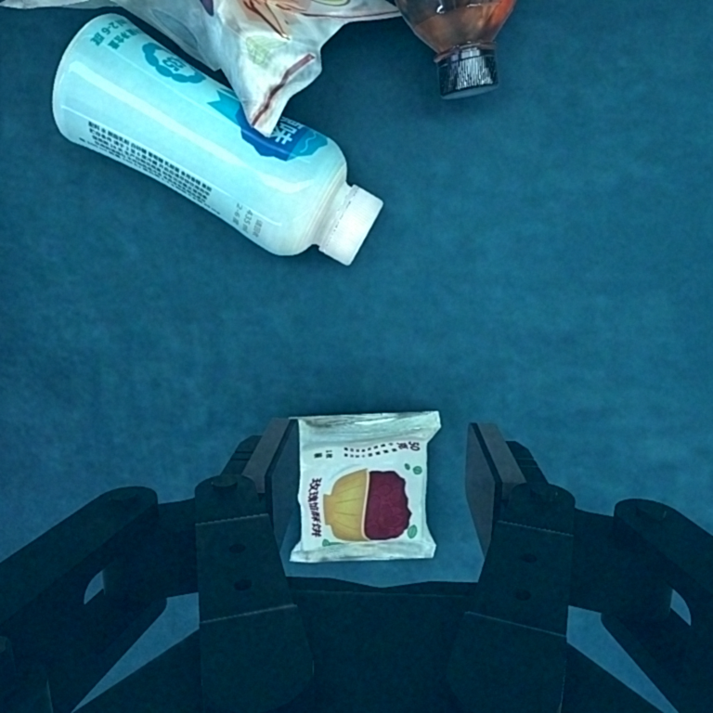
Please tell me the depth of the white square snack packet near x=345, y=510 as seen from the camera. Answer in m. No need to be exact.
Roughly 0.38 m from the viewpoint.
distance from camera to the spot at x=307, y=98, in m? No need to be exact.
0.34 m or so.
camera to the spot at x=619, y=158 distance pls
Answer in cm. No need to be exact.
It's roughly 34 cm from the lens.
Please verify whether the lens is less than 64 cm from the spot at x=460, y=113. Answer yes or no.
yes
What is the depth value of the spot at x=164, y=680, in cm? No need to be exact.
7 cm or so.
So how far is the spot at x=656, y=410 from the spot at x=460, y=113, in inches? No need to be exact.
approx 9 in
